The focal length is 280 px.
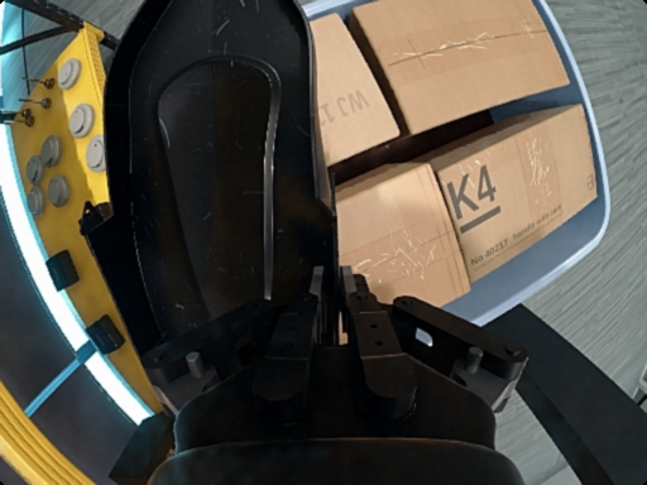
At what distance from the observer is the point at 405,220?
10.58 inches

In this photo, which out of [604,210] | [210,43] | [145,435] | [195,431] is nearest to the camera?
[195,431]

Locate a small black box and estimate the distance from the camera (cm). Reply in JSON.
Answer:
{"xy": [108, 330], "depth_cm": 61.2}

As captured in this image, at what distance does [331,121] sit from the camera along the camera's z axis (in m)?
0.246

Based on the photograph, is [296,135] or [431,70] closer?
[296,135]

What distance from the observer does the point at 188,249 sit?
0.167 meters

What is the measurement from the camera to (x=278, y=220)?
161 millimetres

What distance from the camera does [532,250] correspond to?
0.352 m

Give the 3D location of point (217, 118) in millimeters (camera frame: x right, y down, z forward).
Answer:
(-63, -74, 145)

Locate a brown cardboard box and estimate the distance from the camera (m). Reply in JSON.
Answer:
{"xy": [499, 215], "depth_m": 0.276}

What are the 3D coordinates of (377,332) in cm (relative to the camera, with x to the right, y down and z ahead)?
(1.6, 2.8, 8.0)

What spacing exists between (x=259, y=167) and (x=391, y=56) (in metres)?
0.189

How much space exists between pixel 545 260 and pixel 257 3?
1.489 feet

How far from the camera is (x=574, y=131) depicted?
0.245 m

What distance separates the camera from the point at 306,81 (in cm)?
13.4

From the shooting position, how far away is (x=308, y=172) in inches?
5.92

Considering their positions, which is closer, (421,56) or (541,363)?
(421,56)

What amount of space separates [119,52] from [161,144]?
0.070m

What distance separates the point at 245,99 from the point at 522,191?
0.310 meters
